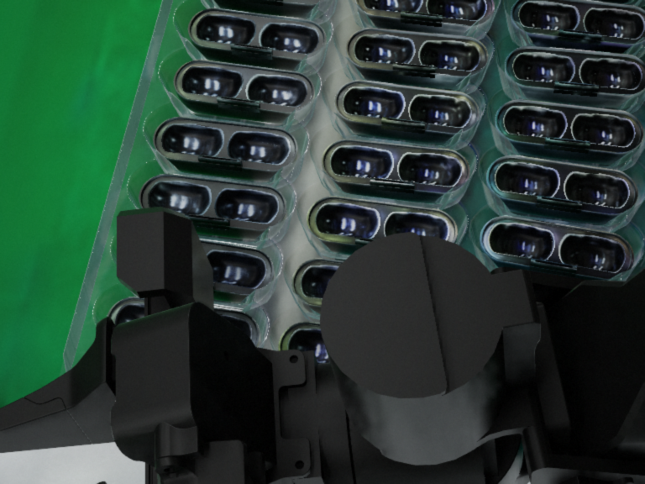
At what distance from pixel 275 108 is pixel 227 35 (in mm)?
54

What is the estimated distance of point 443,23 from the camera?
72.1cm

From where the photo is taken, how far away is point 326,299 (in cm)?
47.8

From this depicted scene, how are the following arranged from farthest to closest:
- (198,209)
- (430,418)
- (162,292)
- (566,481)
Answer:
(198,209) > (162,292) > (566,481) > (430,418)

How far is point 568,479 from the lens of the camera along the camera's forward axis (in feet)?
1.69

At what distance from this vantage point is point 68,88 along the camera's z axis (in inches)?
28.89

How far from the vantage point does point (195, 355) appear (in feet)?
1.63

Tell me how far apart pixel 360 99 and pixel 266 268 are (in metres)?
0.10

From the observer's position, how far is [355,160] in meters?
0.69

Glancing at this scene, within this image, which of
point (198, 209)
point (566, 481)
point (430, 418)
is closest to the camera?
point (430, 418)

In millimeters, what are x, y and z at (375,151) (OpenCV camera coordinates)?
(24, -41, 690)

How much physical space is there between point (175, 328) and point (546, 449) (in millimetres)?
129

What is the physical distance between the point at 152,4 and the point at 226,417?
311mm

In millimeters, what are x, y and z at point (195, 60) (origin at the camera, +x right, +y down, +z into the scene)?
(-60, -85, 717)

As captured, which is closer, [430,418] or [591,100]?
[430,418]

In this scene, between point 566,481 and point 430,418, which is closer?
point 430,418

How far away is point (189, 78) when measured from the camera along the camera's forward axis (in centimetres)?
71.7

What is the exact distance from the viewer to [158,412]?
1.607 feet

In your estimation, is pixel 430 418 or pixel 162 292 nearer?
pixel 430 418

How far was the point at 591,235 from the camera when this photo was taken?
2.179 feet

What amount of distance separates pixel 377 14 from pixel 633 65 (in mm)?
123

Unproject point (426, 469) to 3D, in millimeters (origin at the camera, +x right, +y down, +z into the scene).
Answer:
(36, 80, 535)

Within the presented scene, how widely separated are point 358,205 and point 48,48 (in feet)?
0.60
